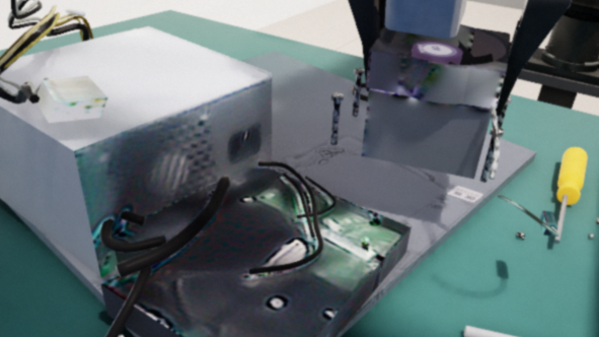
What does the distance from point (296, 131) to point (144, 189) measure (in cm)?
19.1

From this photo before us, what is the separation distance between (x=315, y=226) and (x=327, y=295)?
0.169ft

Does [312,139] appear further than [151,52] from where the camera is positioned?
Yes

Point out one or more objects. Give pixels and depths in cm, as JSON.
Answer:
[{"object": "yellow screwdriver", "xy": [573, 165], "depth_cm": 41.2}]

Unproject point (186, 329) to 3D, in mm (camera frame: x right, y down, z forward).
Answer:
(-53, 76, 242)

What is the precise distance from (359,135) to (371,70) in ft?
0.552

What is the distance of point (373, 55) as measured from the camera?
0.294m

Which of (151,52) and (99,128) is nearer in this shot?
(99,128)

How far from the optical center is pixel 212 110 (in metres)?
0.324

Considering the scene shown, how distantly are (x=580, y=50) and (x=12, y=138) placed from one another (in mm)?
581

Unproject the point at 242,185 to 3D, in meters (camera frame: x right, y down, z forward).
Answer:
(-0.038, 0.011, 0.347)

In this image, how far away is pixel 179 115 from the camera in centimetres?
30.4

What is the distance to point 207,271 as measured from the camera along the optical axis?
27.6 centimetres

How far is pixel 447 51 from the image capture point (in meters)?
0.315

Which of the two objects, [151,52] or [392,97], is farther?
[151,52]

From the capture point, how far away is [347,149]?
441 mm

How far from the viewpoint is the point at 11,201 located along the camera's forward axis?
34.9 centimetres

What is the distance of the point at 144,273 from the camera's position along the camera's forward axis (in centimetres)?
26.5
